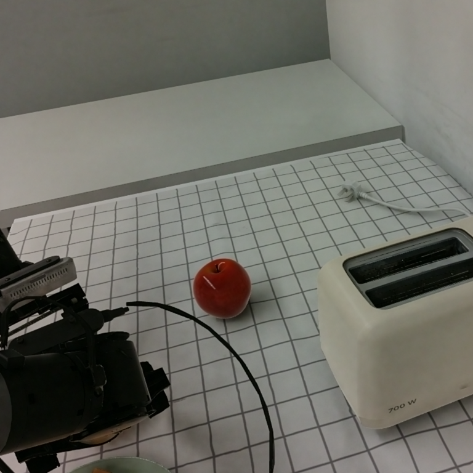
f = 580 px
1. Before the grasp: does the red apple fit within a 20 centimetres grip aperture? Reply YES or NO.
YES
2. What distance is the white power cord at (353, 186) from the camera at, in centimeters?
Roughly 102.8 centimetres from the viewpoint.
